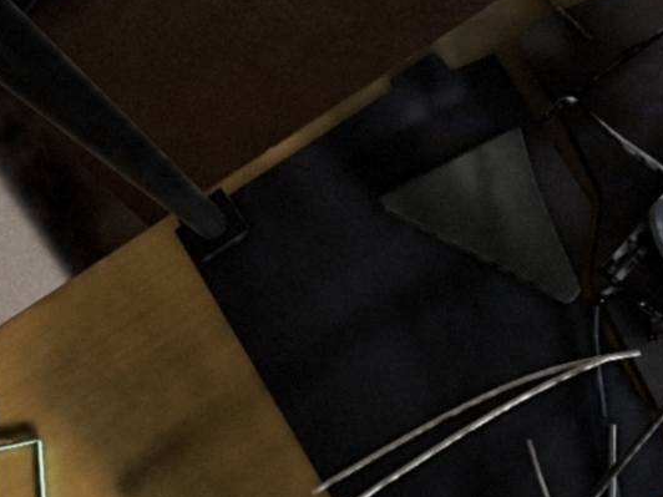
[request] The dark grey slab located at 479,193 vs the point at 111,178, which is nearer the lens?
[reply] The dark grey slab located at 479,193.
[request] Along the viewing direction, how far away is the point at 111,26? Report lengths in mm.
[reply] 1567 millimeters.
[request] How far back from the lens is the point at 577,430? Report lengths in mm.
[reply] 558 millimeters.
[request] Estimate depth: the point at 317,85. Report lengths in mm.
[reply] 1474 millimeters.
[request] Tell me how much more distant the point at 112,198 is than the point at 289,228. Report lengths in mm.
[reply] 841 millimeters.
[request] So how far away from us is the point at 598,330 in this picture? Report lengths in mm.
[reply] 576 millimeters.
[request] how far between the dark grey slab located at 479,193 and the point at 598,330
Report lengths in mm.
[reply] 172 millimeters.
